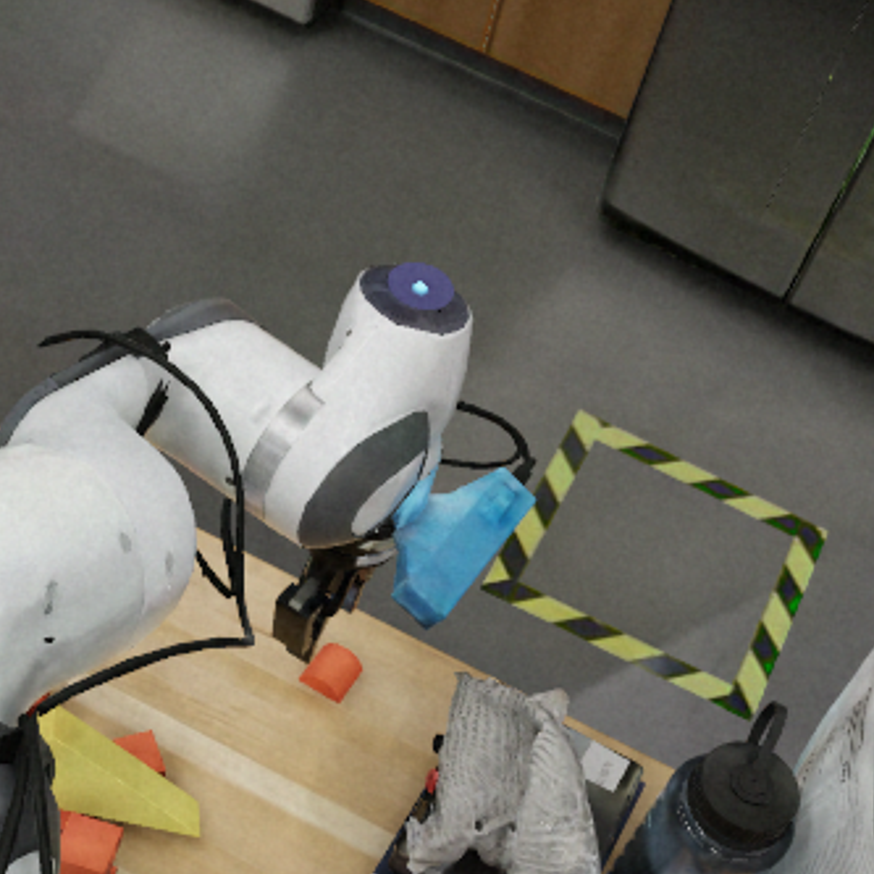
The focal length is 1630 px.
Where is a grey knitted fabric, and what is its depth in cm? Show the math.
Pixel: (499, 807)
Edge pixels: (428, 775), (595, 830)
Size in pixels = √((595 - 428)² + (830 - 775)²) = 176 px
Actual size ≈ 12.4 cm
Distance = focal length × actual size / size in pixels = 1630 × 12.4 / 176 = 114.8 cm
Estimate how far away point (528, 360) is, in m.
2.924
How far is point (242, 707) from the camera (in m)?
1.292
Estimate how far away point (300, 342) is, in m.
2.850
